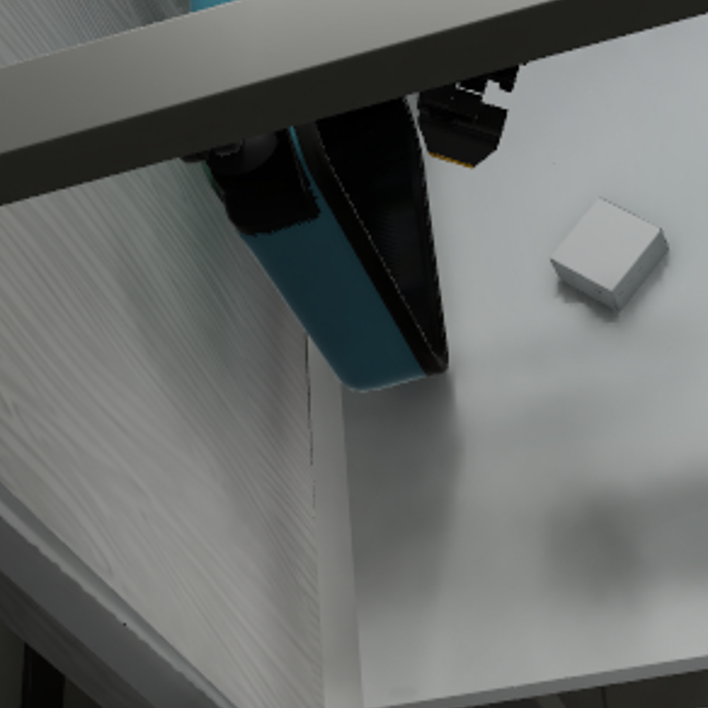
- the small white box width, estimated (m): 0.08
- depth to the small white box (m): 1.63
